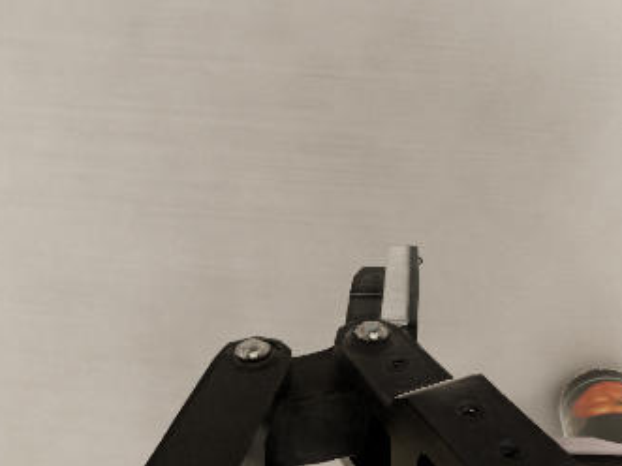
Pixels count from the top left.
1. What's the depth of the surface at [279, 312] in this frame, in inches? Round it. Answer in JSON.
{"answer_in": 14}
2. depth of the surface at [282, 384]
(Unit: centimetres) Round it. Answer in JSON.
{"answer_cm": 11}
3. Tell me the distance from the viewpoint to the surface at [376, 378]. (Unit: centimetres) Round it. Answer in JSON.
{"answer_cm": 11}
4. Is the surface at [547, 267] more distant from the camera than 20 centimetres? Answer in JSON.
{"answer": true}
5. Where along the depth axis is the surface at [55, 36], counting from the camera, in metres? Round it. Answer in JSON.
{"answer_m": 0.35}
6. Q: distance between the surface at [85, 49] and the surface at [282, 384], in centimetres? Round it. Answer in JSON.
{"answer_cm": 27}
